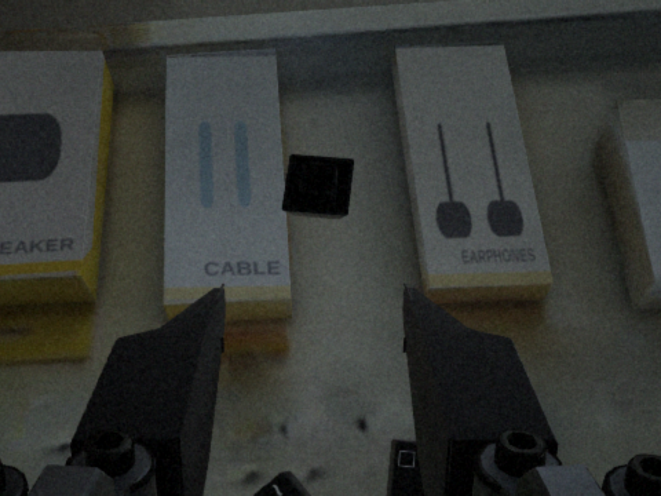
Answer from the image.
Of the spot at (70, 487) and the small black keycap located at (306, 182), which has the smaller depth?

Between the spot at (70, 487) and the small black keycap located at (306, 182), the one more in the foreground is the spot at (70, 487).

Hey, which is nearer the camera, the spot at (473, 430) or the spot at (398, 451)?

Of the spot at (473, 430) and the spot at (398, 451), the one in front from the camera's view is the spot at (473, 430).

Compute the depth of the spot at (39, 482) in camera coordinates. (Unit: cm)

The estimated depth of the spot at (39, 482) from the camera is 7.6 cm.

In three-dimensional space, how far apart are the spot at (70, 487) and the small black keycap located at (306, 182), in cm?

A string stretched from the spot at (70, 487) to the small black keycap located at (306, 182) would measure 16.2 cm.

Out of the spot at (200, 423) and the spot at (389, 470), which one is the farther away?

Between the spot at (389, 470) and the spot at (200, 423), the one that lies farther from the camera is the spot at (389, 470).

